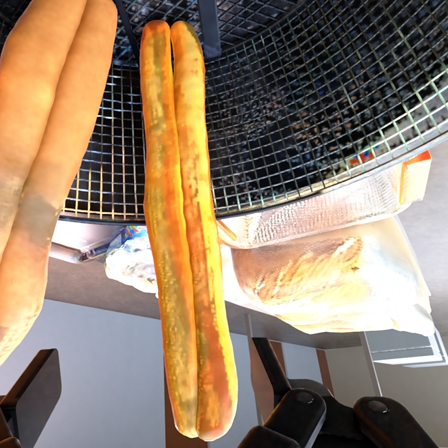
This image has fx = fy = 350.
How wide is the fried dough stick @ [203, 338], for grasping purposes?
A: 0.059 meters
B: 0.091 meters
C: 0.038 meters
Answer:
A: 0.059 meters
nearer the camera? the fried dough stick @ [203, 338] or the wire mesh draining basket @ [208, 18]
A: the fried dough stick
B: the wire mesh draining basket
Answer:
A: the fried dough stick
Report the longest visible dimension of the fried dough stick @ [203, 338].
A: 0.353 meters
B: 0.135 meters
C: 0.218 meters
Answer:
A: 0.353 meters
